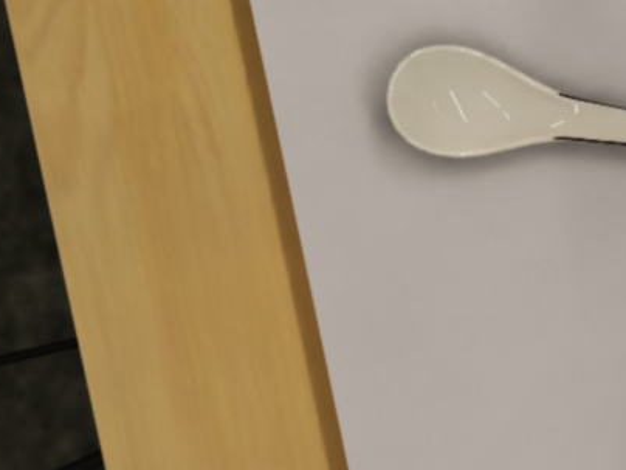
Question: Depth reading at the white ceramic spoon at <474, 90> in centimetres? Tell me briefly.
Answer: 89.7 centimeters from the camera.

Question: Kindly provide the distance between the white ceramic spoon at <474, 90> and the spot at <51, 149>. Give it in centimetres. Tell me briefly.
Answer: Close to 17.4 centimeters.

Question: camera to the spot at <17, 445> longer than camera to the spot at <290, 253>? (Y/N)
Answer: Y.

